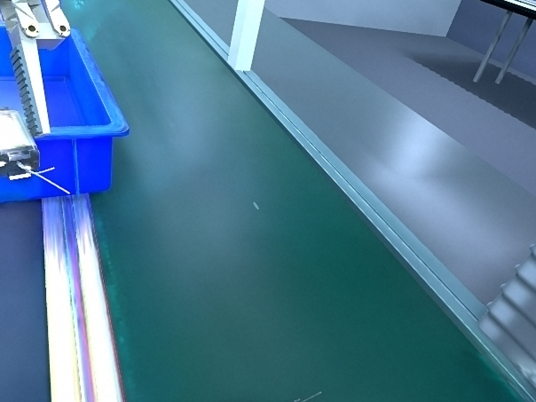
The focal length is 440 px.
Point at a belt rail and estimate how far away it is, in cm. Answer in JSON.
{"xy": [67, 275], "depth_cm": 34.2}
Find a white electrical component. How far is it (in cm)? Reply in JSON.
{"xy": [5, 145], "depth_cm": 26.2}
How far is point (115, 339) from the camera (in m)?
0.314
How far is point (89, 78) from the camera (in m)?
0.481
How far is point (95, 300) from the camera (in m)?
0.328
